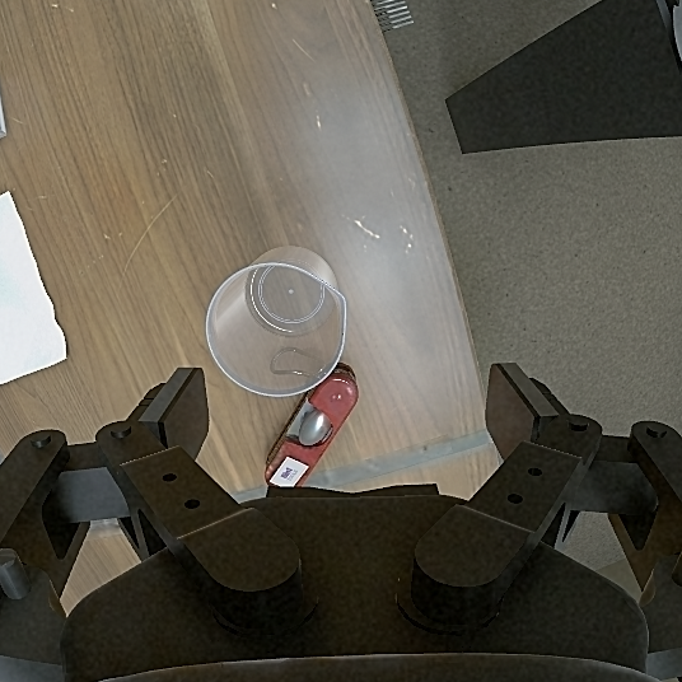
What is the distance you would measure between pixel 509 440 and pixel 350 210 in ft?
0.817

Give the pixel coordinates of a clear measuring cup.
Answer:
(274, 307)

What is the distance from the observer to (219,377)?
0.386 metres

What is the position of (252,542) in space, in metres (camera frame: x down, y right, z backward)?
(0.027, -0.011, -0.062)

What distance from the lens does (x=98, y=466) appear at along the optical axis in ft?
0.323

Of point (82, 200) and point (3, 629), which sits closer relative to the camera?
point (3, 629)

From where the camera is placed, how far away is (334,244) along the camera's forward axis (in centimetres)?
35.2

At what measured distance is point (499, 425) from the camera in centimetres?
13.7

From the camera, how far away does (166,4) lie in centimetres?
29.2

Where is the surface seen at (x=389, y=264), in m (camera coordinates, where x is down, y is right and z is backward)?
(-0.055, 0.035, -0.356)

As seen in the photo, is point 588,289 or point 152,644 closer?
point 152,644

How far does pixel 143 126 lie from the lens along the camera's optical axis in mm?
322

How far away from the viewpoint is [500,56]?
105.8cm

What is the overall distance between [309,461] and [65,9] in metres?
0.403

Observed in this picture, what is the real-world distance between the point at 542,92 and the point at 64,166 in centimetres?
57.6

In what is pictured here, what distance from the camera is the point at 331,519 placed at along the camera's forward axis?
0.260 feet

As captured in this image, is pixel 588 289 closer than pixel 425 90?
No

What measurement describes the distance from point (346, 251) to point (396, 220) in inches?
1.62
